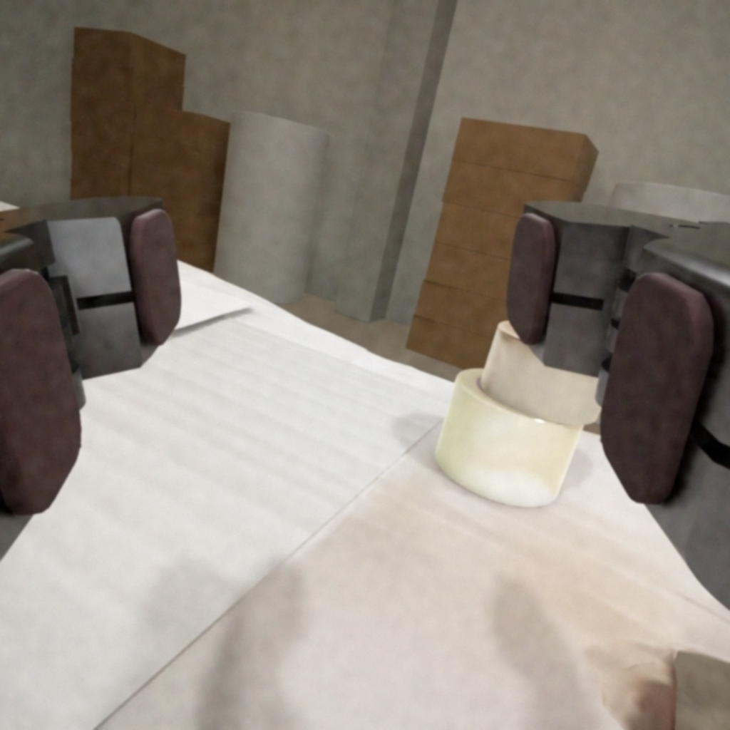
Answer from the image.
Input: How far back from the lens is the surface at (412, 431)?
a. 755 millimetres b. 472 millimetres
Output: b
Input: what is distance of the surface at (48, 296) to the camera
a. 35 millimetres b. 72 millimetres
Output: b
Input: Depth reading at the white foam sheet @ (193, 299)?
a. 343 millimetres b. 1008 millimetres c. 491 millimetres d. 703 millimetres
Output: d
Input: How far are the white foam sheet @ (193, 299) and the surface at (42, 318) from each other?
a. 667 millimetres b. 1299 millimetres
Output: a
Input: Which is nearer in depth, the surface at (42, 318) or the surface at (122, 657)?
a. the surface at (122, 657) b. the surface at (42, 318)
Output: b
Input: Let me know the depth of the surface at (180, 605).
a. 143 millimetres b. 85 millimetres c. 241 millimetres
Output: c
